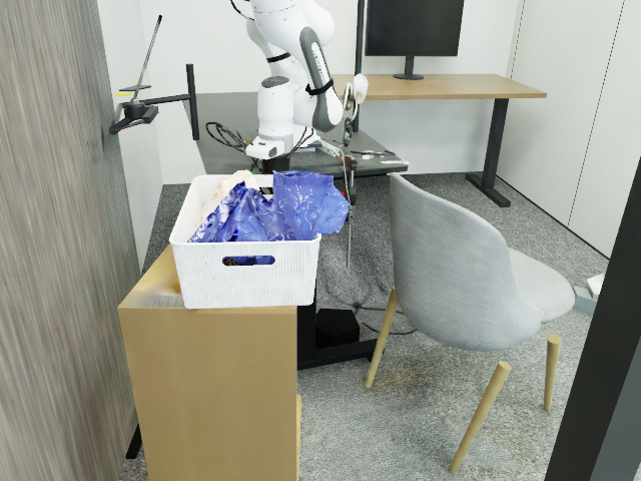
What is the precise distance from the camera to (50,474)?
1123mm

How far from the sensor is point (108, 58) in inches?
83.90

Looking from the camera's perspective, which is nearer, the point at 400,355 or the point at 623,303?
the point at 623,303

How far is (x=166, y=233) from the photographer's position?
2933 mm

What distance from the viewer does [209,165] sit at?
155.0 centimetres

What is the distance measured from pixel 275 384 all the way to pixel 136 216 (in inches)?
63.40

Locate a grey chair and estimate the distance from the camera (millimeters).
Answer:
(487, 303), 1354 millimeters

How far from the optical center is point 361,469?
61.30 inches

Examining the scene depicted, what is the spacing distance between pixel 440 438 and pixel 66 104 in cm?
140.1

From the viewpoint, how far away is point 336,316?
2081 mm

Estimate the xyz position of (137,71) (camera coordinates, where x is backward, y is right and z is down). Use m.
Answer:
(-2.840, -0.967, -0.894)

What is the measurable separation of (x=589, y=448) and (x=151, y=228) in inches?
100.90

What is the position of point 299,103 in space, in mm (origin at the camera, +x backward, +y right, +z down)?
(-1328, -51, -342)

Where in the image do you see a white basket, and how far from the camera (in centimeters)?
(277,281), 105.8 centimeters

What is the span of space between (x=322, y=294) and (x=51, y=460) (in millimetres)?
1418

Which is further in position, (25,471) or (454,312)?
(454,312)

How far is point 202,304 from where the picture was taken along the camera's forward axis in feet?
3.515

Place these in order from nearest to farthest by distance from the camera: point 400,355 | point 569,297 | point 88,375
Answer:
point 88,375, point 569,297, point 400,355

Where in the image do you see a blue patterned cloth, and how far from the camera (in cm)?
(312,213), 108.3 cm

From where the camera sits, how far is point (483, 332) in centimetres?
140.3
